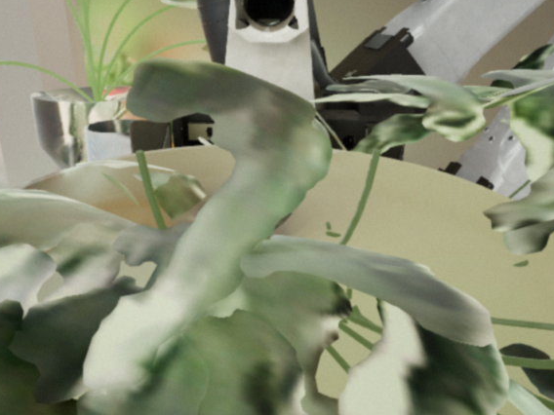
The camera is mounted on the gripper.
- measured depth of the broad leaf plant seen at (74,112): 29.8 in
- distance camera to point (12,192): 4.4 in
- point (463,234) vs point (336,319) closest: point (336,319)
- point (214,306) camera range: 2.7 in
